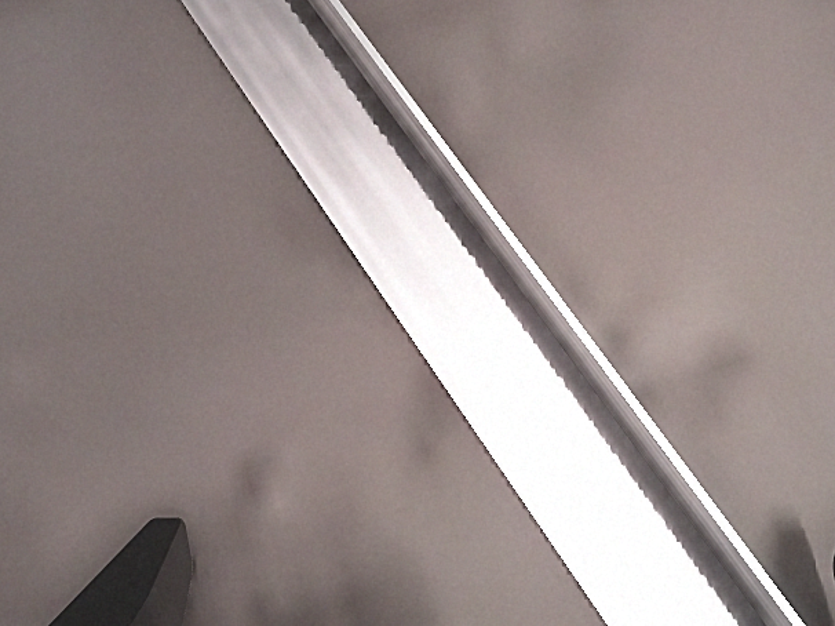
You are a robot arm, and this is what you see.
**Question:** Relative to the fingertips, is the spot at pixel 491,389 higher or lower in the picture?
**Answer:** higher

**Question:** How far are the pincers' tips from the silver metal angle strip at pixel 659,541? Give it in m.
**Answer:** 0.025 metres

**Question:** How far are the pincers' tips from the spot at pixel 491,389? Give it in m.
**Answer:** 0.024 metres

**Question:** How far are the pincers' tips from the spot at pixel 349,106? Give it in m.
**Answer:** 0.074 metres

